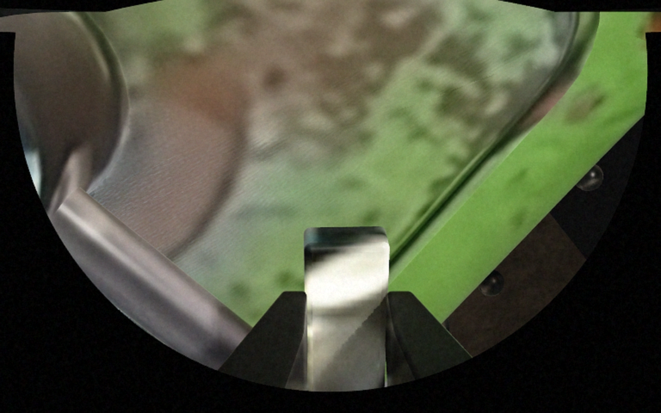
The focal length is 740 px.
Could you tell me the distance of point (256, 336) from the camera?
0.11m

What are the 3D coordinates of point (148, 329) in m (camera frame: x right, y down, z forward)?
(-0.038, 0.026, 0.156)

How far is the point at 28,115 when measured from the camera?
127 mm

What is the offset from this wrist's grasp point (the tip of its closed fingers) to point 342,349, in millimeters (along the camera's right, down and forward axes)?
(1, 6, -1)

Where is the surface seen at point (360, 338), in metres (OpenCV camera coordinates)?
(0.005, 0.023, 0.126)

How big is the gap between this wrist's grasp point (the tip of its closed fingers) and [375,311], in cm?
0.7

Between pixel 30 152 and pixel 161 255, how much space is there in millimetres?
40

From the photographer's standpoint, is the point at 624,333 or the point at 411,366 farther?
the point at 411,366

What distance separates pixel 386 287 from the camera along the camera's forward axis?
12.3 cm

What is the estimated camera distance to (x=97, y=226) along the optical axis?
0.488ft

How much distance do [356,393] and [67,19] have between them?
152 mm

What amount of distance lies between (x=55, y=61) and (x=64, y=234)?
0.03 meters

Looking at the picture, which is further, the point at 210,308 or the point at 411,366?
the point at 210,308

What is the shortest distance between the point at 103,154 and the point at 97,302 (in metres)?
0.15

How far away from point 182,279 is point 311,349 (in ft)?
0.14

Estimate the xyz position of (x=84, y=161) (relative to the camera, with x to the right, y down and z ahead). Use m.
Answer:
(-0.049, -0.009, 0.149)

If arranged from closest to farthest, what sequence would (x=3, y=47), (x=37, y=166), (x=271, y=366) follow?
(x=3, y=47) → (x=271, y=366) → (x=37, y=166)

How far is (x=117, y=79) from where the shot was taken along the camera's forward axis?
163 mm

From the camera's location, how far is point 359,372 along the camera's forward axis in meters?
0.13

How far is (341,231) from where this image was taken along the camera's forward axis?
124mm

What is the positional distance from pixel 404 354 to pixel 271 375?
1.9cm

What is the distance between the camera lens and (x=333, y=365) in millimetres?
128

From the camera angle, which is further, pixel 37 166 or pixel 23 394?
pixel 37 166

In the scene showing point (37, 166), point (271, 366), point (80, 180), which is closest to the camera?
point (271, 366)

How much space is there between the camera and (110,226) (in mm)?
151

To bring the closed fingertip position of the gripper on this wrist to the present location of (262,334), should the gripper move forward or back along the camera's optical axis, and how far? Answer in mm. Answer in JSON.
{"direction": "back", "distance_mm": 19}
